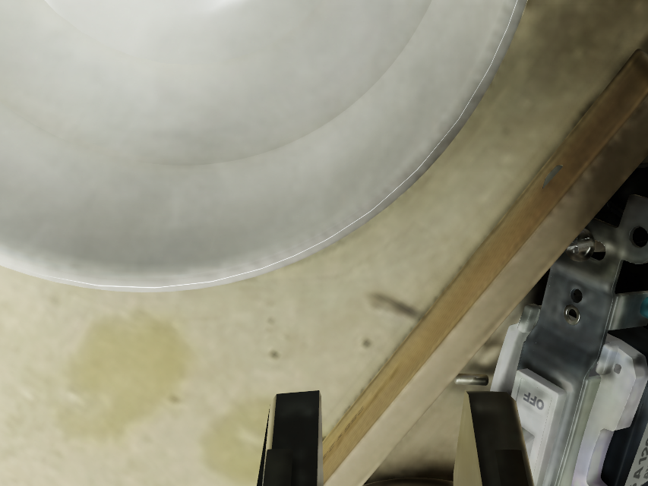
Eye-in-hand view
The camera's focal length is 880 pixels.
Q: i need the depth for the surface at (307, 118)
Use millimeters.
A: roughly 183 mm
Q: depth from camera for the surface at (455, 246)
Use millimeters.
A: roughly 208 mm
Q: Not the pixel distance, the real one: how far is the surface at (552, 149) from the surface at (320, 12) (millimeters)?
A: roughly 60 mm
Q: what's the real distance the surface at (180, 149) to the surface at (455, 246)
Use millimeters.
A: roughly 68 mm
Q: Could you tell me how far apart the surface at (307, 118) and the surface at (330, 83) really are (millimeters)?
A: roughly 9 mm
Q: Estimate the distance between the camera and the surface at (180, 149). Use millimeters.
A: roughly 190 mm
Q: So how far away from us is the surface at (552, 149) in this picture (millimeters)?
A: roughly 195 mm
